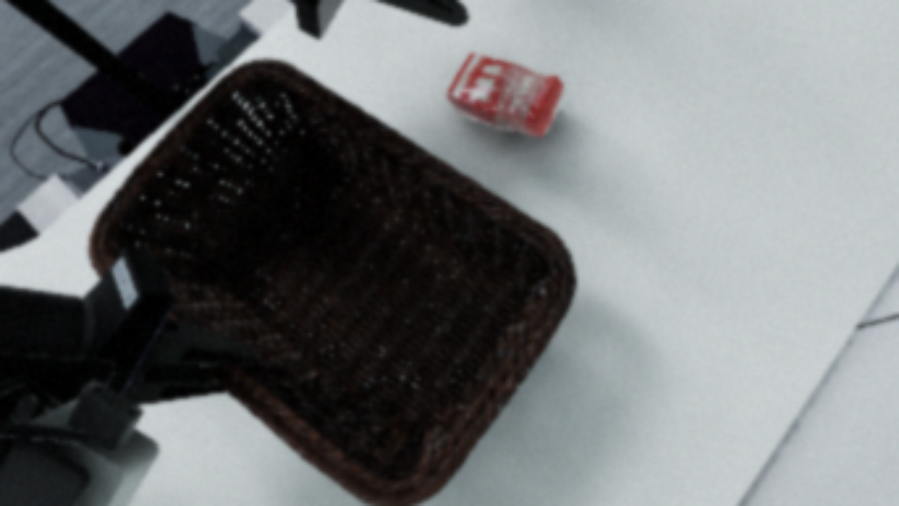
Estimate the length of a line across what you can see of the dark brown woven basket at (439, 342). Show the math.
Real size ~ 19.0 cm
Edges: (236, 399), (423, 149)
Apparent size = sqrt((423 - 236)**2 + (399 - 149)**2) = 312 px
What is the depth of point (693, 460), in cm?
38.9
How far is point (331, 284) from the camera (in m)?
0.435
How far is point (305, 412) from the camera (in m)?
0.337
